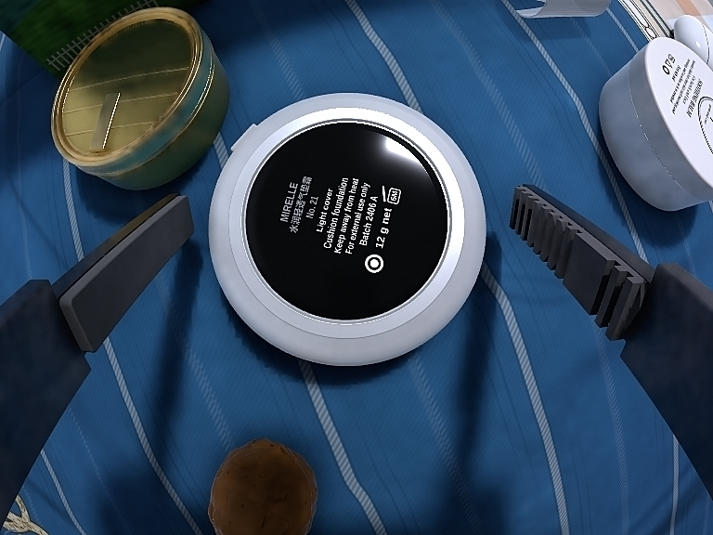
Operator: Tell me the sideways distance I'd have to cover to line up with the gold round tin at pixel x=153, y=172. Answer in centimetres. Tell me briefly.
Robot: Roughly 6.6 centimetres left.
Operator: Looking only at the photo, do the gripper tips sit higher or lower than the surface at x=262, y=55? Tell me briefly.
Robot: The gripper tips are lower in the photo.
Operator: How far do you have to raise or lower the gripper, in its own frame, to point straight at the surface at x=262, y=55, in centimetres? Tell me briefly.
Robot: It's 4.6 centimetres up in the gripper's frame.
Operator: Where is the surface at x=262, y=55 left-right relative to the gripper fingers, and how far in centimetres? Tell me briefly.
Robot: Best guess: 3.4 centimetres left.
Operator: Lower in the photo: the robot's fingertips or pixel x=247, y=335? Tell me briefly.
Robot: In the photo, pixel x=247, y=335 appears lower than the robot's fingertips.
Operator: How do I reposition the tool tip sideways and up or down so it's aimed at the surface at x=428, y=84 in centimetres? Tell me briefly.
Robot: Move the gripper 2.9 centimetres right and 3.3 centimetres up.
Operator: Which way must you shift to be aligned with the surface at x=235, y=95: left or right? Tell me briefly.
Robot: Confirmed: left.
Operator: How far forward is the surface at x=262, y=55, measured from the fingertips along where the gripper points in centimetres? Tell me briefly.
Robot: 5.3 centimetres ahead.
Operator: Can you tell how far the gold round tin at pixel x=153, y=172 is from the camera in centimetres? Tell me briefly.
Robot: It's about 10.4 centimetres away.
